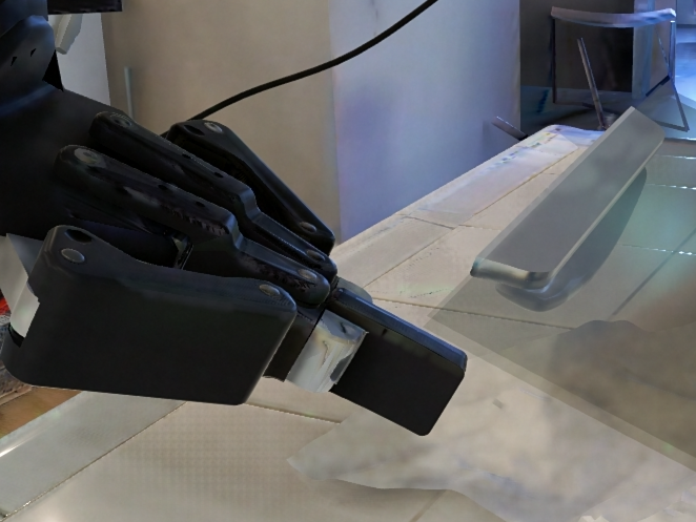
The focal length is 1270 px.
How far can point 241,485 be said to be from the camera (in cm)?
39.9

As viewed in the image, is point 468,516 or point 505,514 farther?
point 468,516

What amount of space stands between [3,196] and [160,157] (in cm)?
4.9

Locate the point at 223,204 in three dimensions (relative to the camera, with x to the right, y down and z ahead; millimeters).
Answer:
(-30, -14, 307)

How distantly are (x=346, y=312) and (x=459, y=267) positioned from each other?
0.289 metres

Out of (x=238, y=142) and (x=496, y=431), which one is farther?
(x=496, y=431)

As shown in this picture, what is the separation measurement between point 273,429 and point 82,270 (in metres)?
0.197

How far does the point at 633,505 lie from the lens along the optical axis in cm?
32.0

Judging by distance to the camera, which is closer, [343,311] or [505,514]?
[343,311]

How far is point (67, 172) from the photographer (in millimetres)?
286

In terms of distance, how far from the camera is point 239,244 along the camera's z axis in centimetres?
29.6

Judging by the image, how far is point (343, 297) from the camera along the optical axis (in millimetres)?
304

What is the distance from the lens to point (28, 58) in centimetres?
30.3

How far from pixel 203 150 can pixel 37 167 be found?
0.210ft

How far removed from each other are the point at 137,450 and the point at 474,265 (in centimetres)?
16.0

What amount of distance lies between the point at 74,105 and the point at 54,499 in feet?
0.443

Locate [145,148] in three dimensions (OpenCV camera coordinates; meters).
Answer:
(-0.049, -0.027, 0.308)

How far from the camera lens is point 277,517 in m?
0.380

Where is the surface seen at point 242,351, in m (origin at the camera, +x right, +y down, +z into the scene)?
(-0.023, 0.020, 0.276)

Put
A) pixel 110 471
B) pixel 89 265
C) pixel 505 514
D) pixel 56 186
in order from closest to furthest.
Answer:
pixel 89 265 → pixel 56 186 → pixel 505 514 → pixel 110 471

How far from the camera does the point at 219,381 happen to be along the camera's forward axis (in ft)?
0.913

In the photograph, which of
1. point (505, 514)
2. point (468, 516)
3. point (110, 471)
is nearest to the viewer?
point (505, 514)

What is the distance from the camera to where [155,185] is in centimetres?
29.2
